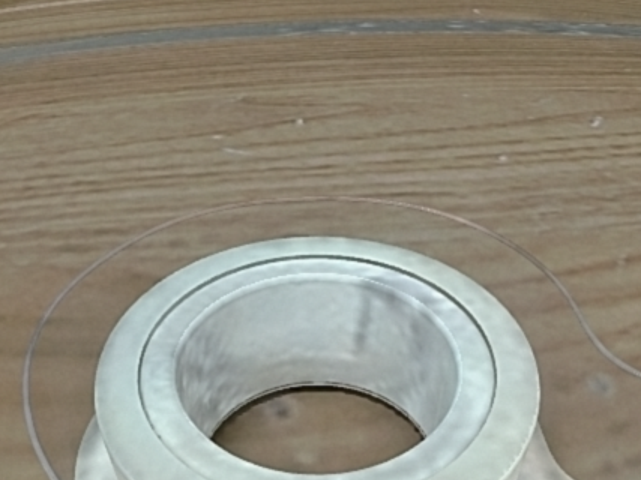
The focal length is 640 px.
whats closer to the camera the small white tape roll @ (557, 458) or the surface at (349, 149)
A. the small white tape roll @ (557, 458) B. the surface at (349, 149)
Answer: A
whats closer to the camera the surface at (260, 134) or the surface at (228, 386)
A. the surface at (260, 134) B. the surface at (228, 386)
Answer: B
whats closer to the camera the surface at (397, 473) or the surface at (276, 168)
A. the surface at (397, 473) B. the surface at (276, 168)
Answer: A
How long would a straight line from the small white tape roll @ (557, 458) to the surface at (201, 357) be?
A. 0.4 inches B. 1.1 inches C. 1.7 inches D. 0.7 inches
Answer: C
Camera-to-surface at (463, 291) range?
A. 2.8 inches B. 1.2 inches C. 1.8 inches D. 4.3 inches
Answer: A
